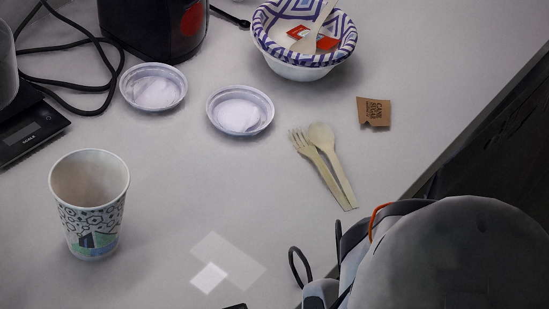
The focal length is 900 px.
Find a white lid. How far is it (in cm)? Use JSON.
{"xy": [245, 114], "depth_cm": 123.9}
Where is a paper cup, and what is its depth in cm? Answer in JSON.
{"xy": [98, 181], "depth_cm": 104.5}
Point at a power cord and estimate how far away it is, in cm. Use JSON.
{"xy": [19, 52], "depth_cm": 126.9}
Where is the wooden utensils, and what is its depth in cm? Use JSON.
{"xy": [326, 172], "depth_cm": 117.2}
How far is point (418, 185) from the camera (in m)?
1.219
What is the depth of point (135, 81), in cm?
126.4
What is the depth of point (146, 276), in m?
1.043
